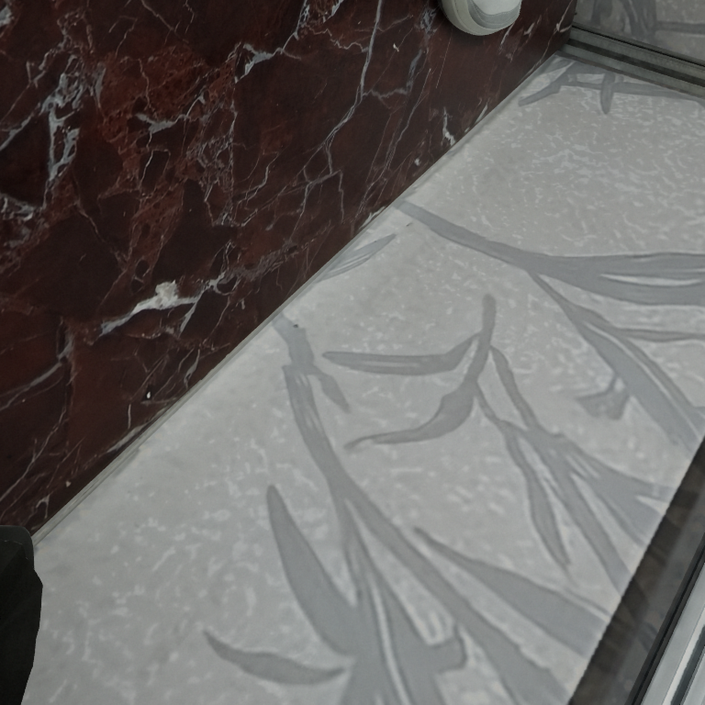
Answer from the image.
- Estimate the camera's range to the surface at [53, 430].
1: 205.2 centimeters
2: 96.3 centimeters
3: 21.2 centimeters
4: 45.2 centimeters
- 4
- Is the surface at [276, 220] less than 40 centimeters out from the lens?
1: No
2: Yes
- 1
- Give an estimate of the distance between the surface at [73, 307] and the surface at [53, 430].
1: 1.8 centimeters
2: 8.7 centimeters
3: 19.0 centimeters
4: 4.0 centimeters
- 2
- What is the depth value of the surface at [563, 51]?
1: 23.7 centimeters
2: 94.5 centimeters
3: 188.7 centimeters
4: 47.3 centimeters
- 2
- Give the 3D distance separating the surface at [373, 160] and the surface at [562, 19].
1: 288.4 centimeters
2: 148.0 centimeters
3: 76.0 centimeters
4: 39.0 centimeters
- 4
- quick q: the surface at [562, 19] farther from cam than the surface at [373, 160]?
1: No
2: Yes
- 2
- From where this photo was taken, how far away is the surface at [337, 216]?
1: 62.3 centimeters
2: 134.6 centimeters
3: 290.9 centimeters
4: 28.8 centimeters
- 1
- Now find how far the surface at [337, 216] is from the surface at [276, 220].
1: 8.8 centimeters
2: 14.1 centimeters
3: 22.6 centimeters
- 1
